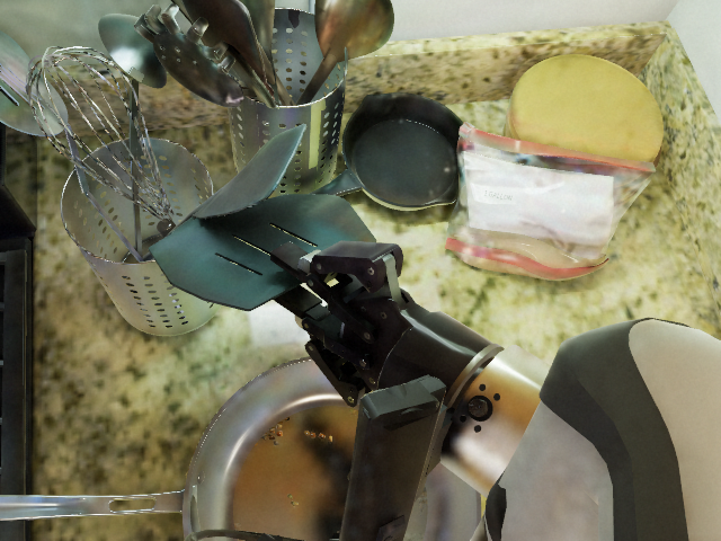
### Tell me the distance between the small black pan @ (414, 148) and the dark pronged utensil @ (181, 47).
around 35.5 centimeters

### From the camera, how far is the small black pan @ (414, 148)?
around 81.8 centimeters

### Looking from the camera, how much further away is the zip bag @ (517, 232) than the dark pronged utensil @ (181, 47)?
around 20.0 centimeters

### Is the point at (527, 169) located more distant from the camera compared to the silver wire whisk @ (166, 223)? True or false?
true

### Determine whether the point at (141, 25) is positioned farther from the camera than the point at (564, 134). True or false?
false

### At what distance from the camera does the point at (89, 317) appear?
around 69.3 centimeters

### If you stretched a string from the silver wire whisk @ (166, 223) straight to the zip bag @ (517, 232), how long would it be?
around 36.9 centimeters

